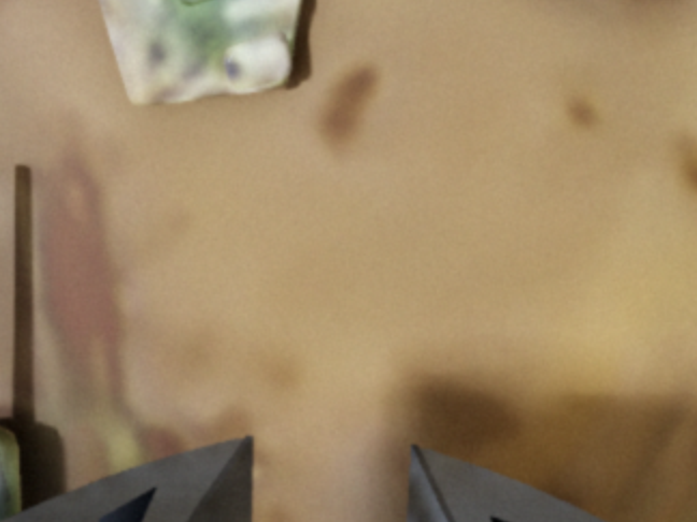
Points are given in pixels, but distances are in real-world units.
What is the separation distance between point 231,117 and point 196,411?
3.7cm

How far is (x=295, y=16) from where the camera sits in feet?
0.434

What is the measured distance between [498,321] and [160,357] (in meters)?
0.041

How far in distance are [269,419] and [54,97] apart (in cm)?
4.6

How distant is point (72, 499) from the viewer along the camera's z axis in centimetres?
9.9

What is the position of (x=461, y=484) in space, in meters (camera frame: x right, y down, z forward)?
(0.010, 0.020, 0.107)

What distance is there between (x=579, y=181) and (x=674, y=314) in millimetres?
21

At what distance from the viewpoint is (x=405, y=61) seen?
137mm

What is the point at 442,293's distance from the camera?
14.5cm

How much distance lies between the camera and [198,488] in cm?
10.3

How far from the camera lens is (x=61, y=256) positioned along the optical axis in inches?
5.57

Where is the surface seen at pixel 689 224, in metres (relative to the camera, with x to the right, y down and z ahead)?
(0.041, -0.004, 0.144)

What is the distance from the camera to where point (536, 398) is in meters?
0.150

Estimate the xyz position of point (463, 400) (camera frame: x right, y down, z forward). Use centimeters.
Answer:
(1.4, 1.7, 14.9)

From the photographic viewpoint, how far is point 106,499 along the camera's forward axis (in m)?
0.100

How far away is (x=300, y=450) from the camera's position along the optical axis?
150 millimetres
